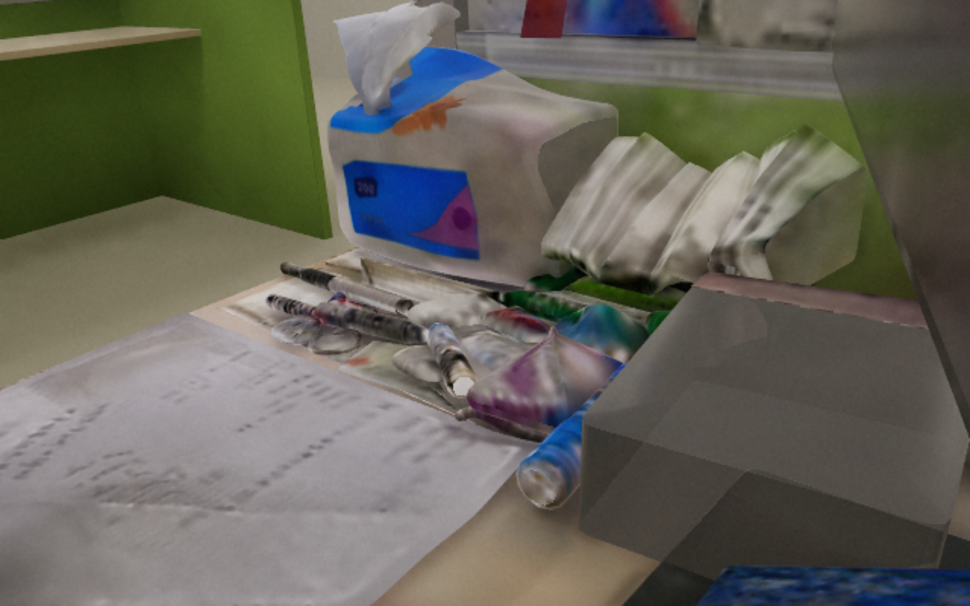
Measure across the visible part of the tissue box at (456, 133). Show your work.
Real size ≈ 16.5 cm
Endpoints: (412, 266), (482, 59)
Size in pixels = √((482 − 412)² + (266 − 59)²) = 219 px
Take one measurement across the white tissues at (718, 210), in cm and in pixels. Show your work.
Real size ≈ 17.8 cm
Endpoints: (556, 218), (863, 203)
Size in pixels = √((863 − 556)² + (218 − 203)²) = 307 px
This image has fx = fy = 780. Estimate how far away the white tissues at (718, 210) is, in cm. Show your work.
Distance from the camera = focal length × real size / size in pixels = 780 × 17.8 / 307 = 45.2 cm
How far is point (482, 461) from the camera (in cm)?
36.3
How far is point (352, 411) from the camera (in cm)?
41.5
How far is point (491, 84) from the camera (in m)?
0.554
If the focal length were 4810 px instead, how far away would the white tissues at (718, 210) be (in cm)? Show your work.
Distance from the camera = focal length × real size / size in pixels = 4810 × 17.8 / 307 = 278.9 cm
